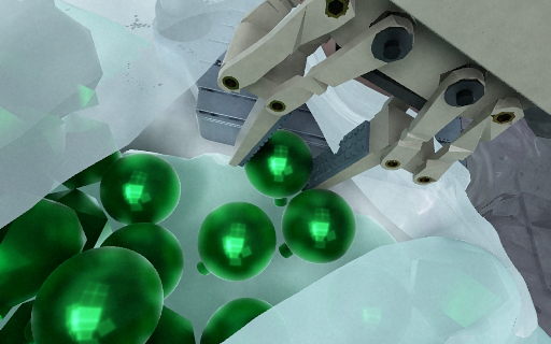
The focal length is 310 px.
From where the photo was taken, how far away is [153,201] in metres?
0.147

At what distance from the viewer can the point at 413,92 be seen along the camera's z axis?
0.104 meters

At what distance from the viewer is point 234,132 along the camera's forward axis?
191mm

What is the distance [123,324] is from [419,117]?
114mm

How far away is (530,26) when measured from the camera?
6.9 cm

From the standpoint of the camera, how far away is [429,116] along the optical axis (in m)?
0.104

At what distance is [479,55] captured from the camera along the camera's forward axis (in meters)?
0.077

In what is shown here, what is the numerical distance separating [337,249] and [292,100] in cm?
7.5

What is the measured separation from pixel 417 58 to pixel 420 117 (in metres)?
0.023

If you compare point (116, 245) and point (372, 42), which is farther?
point (116, 245)

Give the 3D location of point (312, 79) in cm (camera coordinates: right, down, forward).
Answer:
(1.2, -2.9, 9.9)

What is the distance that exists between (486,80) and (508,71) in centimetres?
1.4

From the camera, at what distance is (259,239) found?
0.456 feet

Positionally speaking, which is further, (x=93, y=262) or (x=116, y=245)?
(x=116, y=245)

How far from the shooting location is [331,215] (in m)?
0.144

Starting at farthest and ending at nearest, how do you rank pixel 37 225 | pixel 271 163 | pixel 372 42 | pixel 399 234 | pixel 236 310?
pixel 399 234
pixel 271 163
pixel 236 310
pixel 37 225
pixel 372 42

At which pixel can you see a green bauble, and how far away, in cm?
[273,175], 15.6 cm

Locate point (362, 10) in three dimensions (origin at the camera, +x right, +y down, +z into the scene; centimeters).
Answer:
(2.3, -4.2, 8.2)
